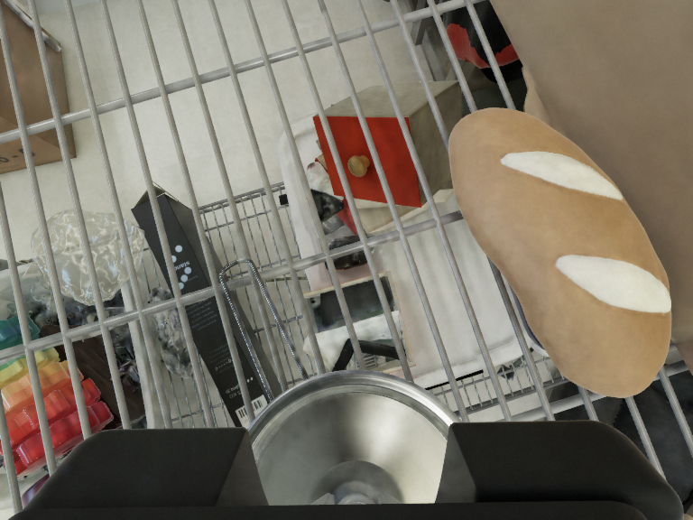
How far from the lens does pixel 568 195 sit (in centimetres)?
16.3

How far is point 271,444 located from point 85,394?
1.868 feet

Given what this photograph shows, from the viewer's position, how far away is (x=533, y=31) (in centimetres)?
21.6

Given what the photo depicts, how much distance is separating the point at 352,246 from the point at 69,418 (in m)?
0.56

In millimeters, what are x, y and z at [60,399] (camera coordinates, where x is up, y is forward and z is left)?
(-190, 563, 390)

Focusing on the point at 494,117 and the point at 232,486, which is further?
the point at 494,117

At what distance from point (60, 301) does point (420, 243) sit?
1.673 feet

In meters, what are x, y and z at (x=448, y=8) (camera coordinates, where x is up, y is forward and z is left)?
(0.145, 0.240, -0.059)

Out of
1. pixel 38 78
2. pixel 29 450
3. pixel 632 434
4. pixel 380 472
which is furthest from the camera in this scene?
pixel 38 78

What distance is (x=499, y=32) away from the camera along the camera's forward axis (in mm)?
476

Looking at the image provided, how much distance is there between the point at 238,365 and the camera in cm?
20.7

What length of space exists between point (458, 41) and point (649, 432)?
74.4cm

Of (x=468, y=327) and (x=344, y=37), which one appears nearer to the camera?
(x=344, y=37)

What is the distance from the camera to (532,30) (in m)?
0.22

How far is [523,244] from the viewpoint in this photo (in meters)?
0.17

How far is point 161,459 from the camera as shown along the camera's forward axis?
0.04m

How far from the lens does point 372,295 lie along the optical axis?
1.895 ft
